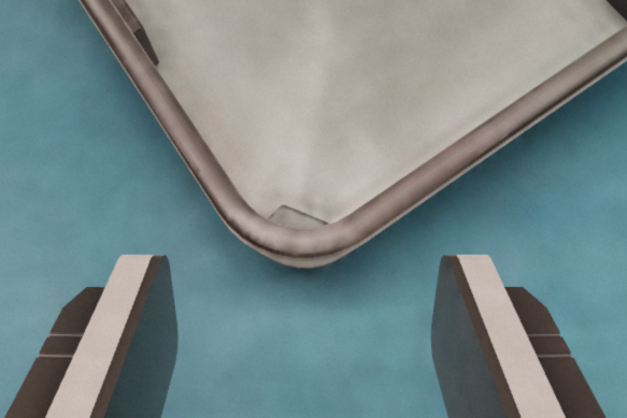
lateral correction for the spot at pixel [500, 229]	right
lateral and vertical TCP move to the spot at pixel [229, 379] (centimetres; use signs: + is left and up)	[2, -5]
depth to the spot at pixel [500, 229] (centimetres)	17
forward TCP travel left to the spot at pixel [229, 379] (centimetres)	4
L/R offset from the fingertips to the spot at pixel [547, 287] (centimetres; count left as positive)	-6
